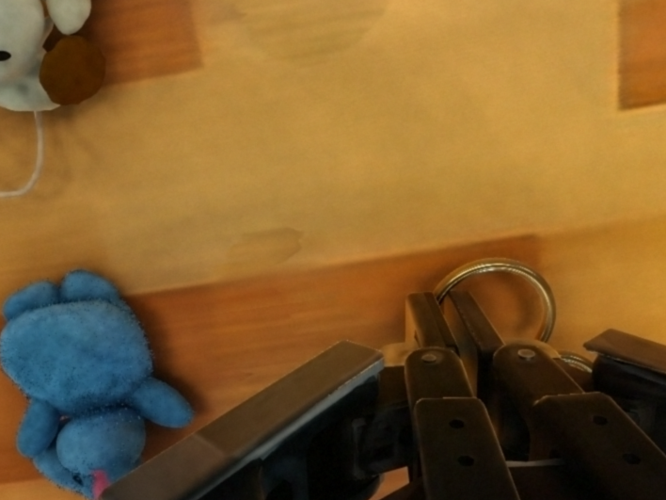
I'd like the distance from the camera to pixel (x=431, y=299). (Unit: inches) 6.2 inches.
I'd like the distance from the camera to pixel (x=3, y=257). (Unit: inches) 6.7 inches.
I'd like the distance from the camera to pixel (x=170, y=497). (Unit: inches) 3.2 inches.
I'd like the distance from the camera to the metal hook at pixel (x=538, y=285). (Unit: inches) 6.4 inches.
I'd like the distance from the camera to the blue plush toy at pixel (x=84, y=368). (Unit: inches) 6.2 inches.
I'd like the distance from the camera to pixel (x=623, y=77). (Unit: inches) 6.3 inches.
